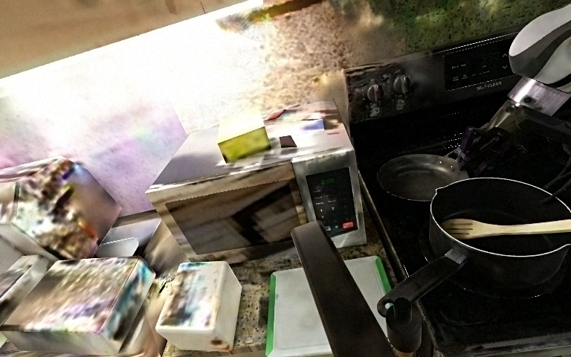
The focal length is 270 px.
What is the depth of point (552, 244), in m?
0.501
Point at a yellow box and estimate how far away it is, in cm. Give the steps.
Position in the image: (247, 141)
Endpoints: (217, 143), (265, 127)
Apparent span = sqrt((265 - 217)**2 + (143 - 127)**2) = 51 px
True span ~ 11.0 cm
Depth = focal length * true span / apparent span = 270 * 11.0 / 51 = 58.2 cm
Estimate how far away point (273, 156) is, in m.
0.598
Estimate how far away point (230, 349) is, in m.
0.565
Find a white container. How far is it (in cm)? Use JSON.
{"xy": [204, 324], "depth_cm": 51.7}
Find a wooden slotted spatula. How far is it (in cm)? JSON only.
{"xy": [478, 229], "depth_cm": 53.3}
